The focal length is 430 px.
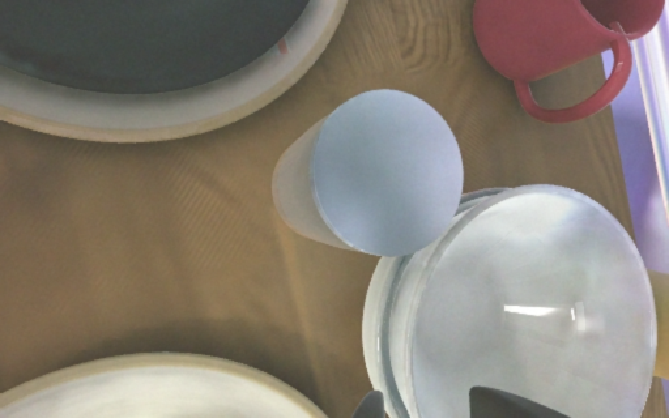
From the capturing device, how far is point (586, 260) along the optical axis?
0.249m

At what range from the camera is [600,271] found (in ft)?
0.808

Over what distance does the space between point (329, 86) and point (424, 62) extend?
72 mm

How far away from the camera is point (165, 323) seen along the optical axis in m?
0.235

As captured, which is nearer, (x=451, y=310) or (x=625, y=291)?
(x=625, y=291)

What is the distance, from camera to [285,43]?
240 millimetres

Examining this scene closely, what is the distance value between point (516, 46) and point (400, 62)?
2.93 inches

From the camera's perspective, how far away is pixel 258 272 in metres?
0.253

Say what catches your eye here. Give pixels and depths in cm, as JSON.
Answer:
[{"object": "red mug", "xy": [524, 33], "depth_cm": 26.8}]

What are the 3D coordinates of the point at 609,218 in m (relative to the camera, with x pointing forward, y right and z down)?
(0.222, 0.141, 0.005)

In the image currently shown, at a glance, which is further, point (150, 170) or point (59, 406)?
point (150, 170)

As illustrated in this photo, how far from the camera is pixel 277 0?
0.762ft

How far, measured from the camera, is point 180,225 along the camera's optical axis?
9.42 inches

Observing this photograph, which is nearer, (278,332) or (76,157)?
(76,157)

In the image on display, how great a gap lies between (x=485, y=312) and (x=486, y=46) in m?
0.180

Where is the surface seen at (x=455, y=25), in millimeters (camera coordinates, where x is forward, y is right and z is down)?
(304, 85, -129)

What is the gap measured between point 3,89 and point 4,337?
11.8 centimetres

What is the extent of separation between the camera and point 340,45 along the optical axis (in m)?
0.274
